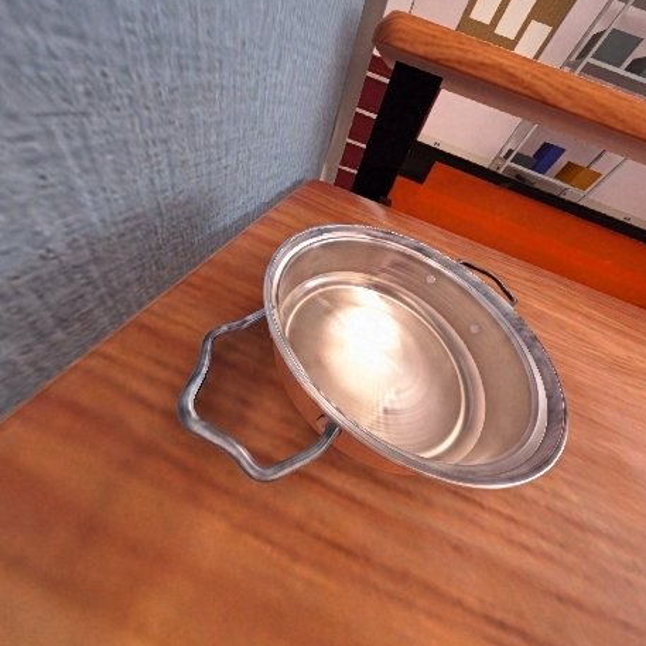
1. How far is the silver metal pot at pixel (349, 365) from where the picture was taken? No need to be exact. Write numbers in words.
Nine centimetres
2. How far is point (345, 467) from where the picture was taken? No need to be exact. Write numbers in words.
Seven centimetres
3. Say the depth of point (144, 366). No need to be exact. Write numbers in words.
Seven centimetres
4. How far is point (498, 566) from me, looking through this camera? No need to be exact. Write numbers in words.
Seven centimetres
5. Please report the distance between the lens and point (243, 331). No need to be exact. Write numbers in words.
Nine centimetres
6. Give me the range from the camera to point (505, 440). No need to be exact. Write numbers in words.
Seven centimetres
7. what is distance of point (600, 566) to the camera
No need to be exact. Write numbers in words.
Eight centimetres
